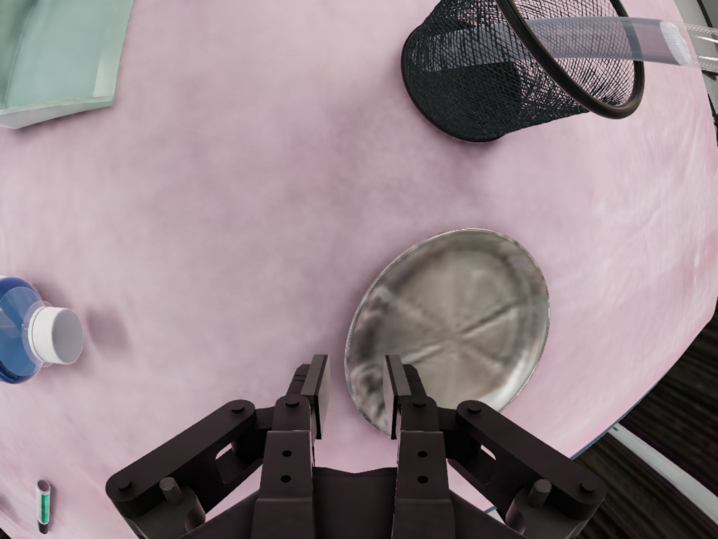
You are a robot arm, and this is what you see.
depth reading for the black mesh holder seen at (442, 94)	12.9 cm
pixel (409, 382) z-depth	12.2 cm
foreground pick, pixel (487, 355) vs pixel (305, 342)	pixel (305, 342)
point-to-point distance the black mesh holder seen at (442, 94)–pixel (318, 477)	15.7 cm
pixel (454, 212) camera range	17.0 cm
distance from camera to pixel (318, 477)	6.8 cm
